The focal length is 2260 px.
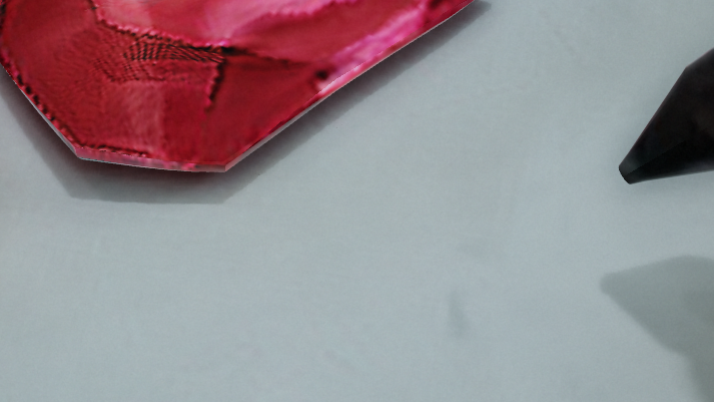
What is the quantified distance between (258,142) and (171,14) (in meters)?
0.020

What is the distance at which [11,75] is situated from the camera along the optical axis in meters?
0.253

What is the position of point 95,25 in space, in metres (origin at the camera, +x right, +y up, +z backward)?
(-0.030, 0.020, -0.257)

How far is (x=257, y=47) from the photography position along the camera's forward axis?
0.255m

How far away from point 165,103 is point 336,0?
0.082 ft

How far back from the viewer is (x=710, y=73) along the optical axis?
22.7cm

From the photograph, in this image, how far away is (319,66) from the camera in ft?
0.830

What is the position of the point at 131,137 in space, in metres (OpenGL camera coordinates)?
(-0.025, 0.007, -0.246)

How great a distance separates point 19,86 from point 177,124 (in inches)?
0.75

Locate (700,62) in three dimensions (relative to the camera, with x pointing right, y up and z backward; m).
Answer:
(0.035, 0.014, -0.229)

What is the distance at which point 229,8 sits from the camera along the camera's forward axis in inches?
10.10

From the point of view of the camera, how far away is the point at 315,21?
0.257m

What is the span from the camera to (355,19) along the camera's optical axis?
0.258 metres

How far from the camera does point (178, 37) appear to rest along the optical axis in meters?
0.254

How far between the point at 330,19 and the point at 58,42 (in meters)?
0.031

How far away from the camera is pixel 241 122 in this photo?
24.9 cm
